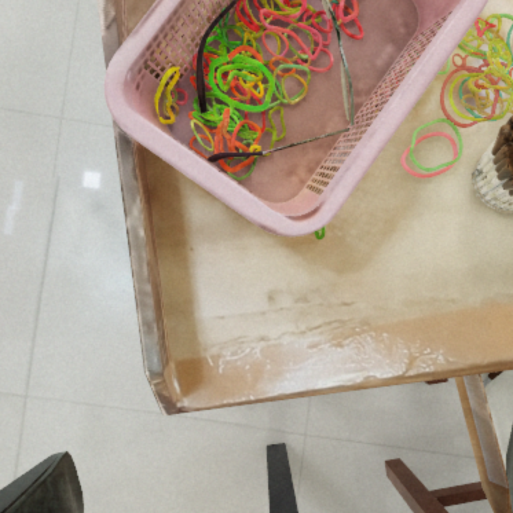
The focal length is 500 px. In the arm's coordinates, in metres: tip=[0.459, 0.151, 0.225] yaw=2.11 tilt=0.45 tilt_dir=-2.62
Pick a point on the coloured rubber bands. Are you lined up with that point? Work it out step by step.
Coloured rubber bands: pixel (493, 58)
Spot straight below the gripper: (268, 344)
Offset right in the image ≈ 0.179 m
Offset up in the image ≈ 0.200 m
Image right, in the arm's axes = (cos(yaw), sin(yaw)) = (cos(2.11), sin(2.11)) = (-0.513, 0.858)
Image up, in the arm's axes = (-sin(yaw), cos(yaw)) = (-0.858, -0.513)
Move = offset right * image right + offset up * image up = 0.179 * (-0.513, 0.858) + 0.200 * (-0.858, -0.513) = (-0.263, 0.051) m
New position = tip + move = (0.459, 0.151) + (-0.263, 0.051) = (0.196, 0.202) m
Distance to move = sqrt((-0.263)^2 + 0.051^2) = 0.268 m
Lined up (within 0.02 m)? 0.268 >= 0.02, so no
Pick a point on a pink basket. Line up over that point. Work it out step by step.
Pink basket: pixel (274, 187)
Spot straight below the gripper: (268, 344)
Offset right in the image ≈ 0.011 m
Offset up in the image ≈ 0.114 m
Image right, in the arm's axes = (cos(yaw), sin(yaw)) = (cos(2.11), sin(2.11)) = (-0.513, 0.858)
Image up, in the arm's axes = (-sin(yaw), cos(yaw)) = (-0.858, -0.513)
Move = offset right * image right + offset up * image up = 0.011 * (-0.513, 0.858) + 0.114 * (-0.858, -0.513) = (-0.103, -0.049) m
New position = tip + move = (0.459, 0.151) + (-0.103, -0.049) = (0.356, 0.102) m
Distance to move = sqrt((-0.103)^2 + (-0.049)^2) = 0.114 m
Lined up before the move (within 0.02 m)? 0.114 >= 0.02, so no
